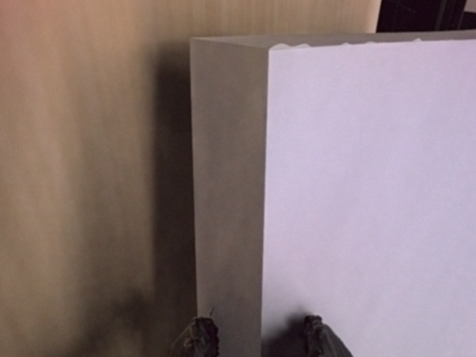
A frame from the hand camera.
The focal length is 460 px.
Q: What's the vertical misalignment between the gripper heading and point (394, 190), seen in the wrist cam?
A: Up by 2.5cm.
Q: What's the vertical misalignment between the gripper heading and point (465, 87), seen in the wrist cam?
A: Up by 4.3cm.
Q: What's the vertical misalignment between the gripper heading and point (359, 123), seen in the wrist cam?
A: Up by 4.4cm.
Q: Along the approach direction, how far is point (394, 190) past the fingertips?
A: 1.9cm.
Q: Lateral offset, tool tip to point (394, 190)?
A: Right by 2.9cm.
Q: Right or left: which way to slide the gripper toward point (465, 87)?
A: Right.
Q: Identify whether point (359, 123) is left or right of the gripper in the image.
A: Right.
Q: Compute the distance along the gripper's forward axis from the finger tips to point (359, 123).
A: 1.0cm.
